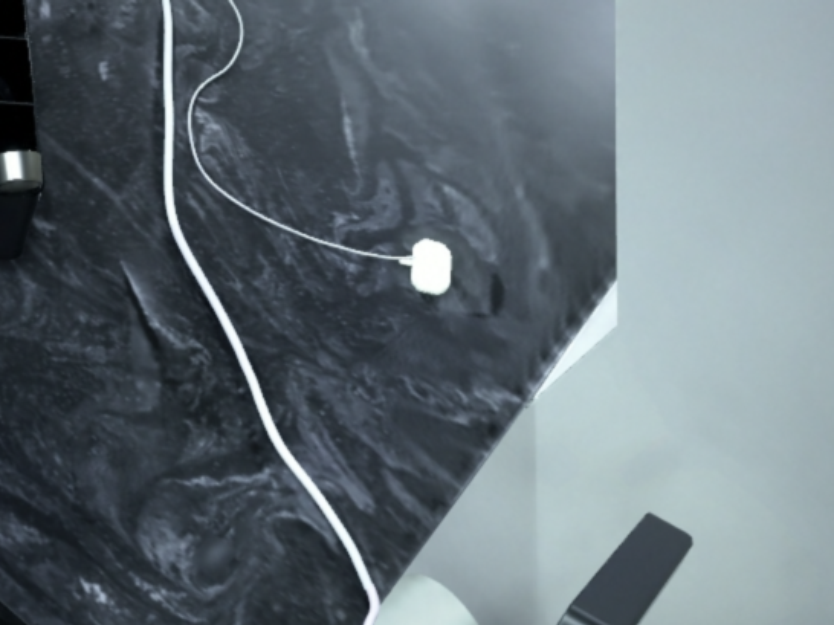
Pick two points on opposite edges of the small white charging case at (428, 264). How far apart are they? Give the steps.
True size ≈ 5.5 cm
Endpoints: (412, 247), (448, 287)
Apparent size = sqrt((448 - 412)^2 + (287 - 247)^2) = 54 px
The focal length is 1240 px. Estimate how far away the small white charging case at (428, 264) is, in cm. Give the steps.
Distance = focal length * true size / apparent size = 1240 * 5.5 / 54 = 126.3 cm
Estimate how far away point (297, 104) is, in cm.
131.7
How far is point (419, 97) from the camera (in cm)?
137.6
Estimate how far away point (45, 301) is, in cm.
112.0
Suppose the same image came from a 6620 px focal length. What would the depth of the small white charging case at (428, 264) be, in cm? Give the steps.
Distance = focal length * true size / apparent size = 6620 * 5.5 / 54 = 674.3 cm
